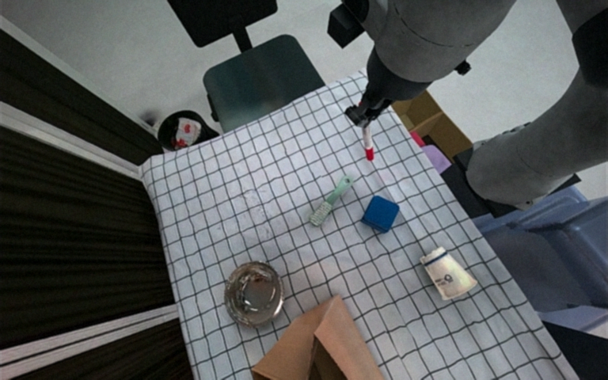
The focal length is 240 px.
Along the camera's viewing axis, the white paper cup near (456,276) is forty-six centimetres out.
Along the camera's viewing axis, the light green brush near (341,188) is sixty centimetres out.
Along the camera's viewing axis, the small blue box near (377,219) is fifty-two centimetres out.
Along the camera's viewing axis, the silver metal bowl near (242,294) is fifty-five centimetres out.
Along the camera's viewing axis, point (404,218) is fifty-six centimetres out.
Along the camera's viewing axis, point (199,135) is one hundred eighteen centimetres out.
Relative to the camera, point (359,294) sits at a depth of fifty-three centimetres.
When point (210,92) and point (305,165) are compared by camera distance, the farther is point (210,92).
